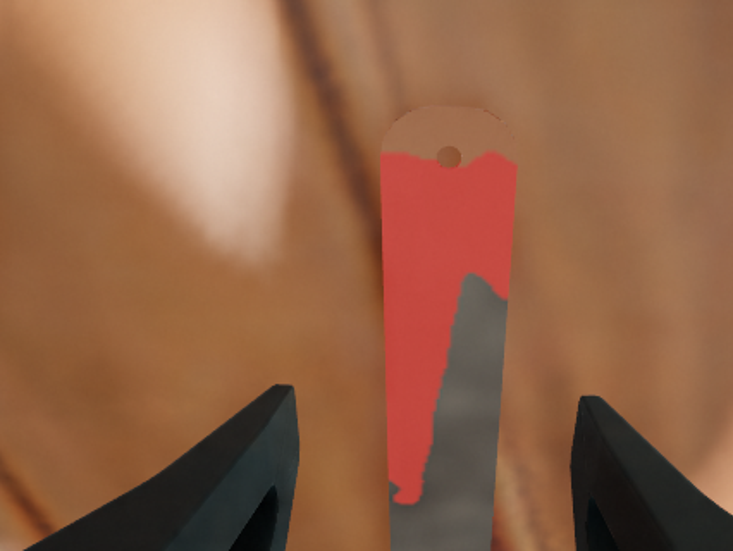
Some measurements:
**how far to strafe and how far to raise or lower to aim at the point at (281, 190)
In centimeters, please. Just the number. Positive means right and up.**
[-2.6, 2.7]

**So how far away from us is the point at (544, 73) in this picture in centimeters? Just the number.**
11.4

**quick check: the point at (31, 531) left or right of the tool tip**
left

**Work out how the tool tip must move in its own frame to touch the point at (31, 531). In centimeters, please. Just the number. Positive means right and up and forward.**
[-8.7, -5.3, 2.2]

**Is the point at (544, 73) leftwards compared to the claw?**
No.

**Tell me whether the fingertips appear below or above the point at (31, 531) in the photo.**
Above.

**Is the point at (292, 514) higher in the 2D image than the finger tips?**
No.

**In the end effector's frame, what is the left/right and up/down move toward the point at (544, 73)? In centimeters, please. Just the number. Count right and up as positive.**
[1.5, 4.6]

